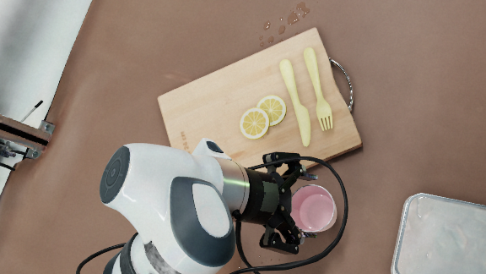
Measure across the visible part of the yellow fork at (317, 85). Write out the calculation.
Physical size ≈ 13.6 cm
Opposite edges: (309, 47), (325, 117)
Size in pixels = sqrt((325 - 309)^2 + (117 - 47)^2) = 72 px
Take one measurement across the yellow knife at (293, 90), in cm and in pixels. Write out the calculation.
Physical size ≈ 16.2 cm
Opposite edges: (284, 59), (309, 141)
Size in pixels = sqrt((309 - 284)^2 + (141 - 59)^2) = 86 px
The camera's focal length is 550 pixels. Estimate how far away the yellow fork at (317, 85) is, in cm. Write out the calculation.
Depth = focal length * physical size / size in pixels = 550 * 13.6 / 72 = 103.9 cm
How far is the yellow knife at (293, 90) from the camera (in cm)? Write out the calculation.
Depth = focal length * physical size / size in pixels = 550 * 16.2 / 86 = 103.6 cm
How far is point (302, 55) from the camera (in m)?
1.008
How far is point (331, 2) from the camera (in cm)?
103.7
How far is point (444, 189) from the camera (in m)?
0.913
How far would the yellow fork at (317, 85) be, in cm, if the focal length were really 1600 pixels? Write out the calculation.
Depth = focal length * physical size / size in pixels = 1600 * 13.6 / 72 = 302.2 cm
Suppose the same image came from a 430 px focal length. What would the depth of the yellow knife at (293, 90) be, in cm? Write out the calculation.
Depth = focal length * physical size / size in pixels = 430 * 16.2 / 86 = 81.0 cm
